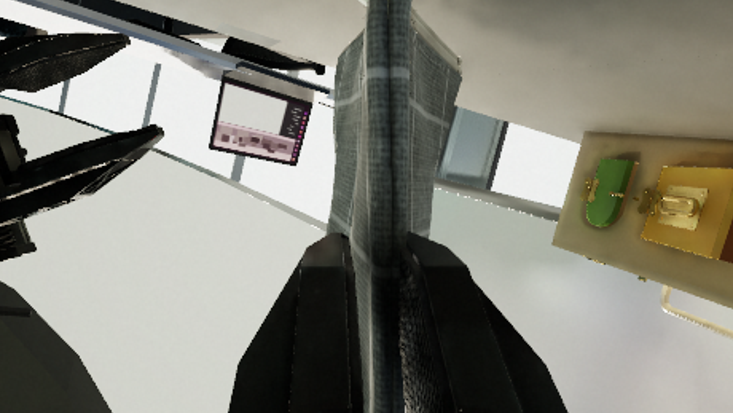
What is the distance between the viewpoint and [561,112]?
520 mm

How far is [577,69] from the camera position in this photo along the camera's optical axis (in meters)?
0.347

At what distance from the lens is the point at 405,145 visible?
8.9cm

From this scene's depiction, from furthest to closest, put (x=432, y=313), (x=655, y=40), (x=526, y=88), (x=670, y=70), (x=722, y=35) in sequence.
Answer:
(x=526, y=88), (x=670, y=70), (x=655, y=40), (x=722, y=35), (x=432, y=313)

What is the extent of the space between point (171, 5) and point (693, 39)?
1.295ft

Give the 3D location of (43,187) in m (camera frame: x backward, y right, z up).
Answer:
(-0.181, -0.122, 0.007)

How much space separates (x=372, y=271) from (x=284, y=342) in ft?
0.097

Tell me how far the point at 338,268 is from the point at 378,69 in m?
0.036

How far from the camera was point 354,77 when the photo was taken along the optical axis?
0.482ft

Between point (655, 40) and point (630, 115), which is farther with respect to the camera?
point (630, 115)

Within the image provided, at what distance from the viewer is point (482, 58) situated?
0.375m

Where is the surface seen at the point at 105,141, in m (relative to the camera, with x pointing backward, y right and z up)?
(-0.178, -0.097, 0.024)

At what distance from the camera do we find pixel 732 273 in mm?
439

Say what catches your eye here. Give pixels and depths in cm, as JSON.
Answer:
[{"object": "wooden lock box", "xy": [679, 201], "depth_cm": 46.1}]

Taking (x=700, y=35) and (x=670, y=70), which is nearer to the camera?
(x=700, y=35)

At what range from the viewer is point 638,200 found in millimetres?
523

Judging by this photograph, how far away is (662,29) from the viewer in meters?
0.245

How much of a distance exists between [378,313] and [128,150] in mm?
133
